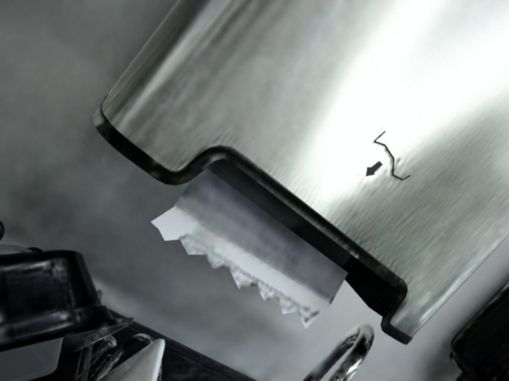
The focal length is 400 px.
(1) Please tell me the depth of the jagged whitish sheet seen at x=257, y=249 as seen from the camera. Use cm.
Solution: about 34.9 cm
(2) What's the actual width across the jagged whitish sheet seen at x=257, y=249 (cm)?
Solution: about 6.2 cm
